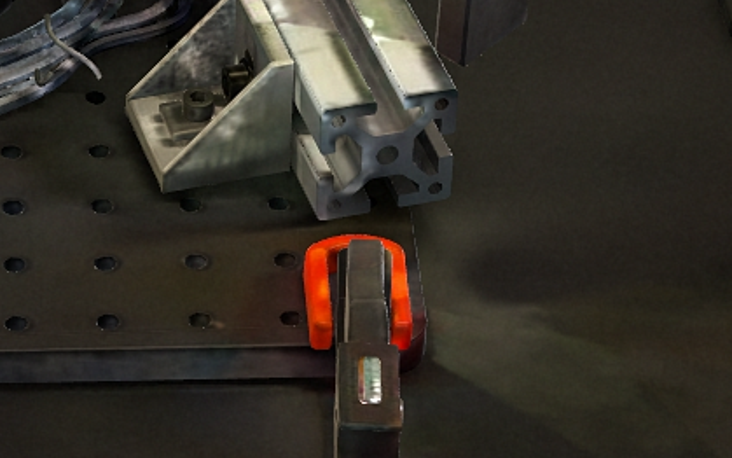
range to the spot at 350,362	42.8 in
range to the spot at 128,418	44.5 in
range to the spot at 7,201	46.5 in
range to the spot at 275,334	45.0 in
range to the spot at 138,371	44.9 in
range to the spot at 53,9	49.3 in
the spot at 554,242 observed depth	47.1 in
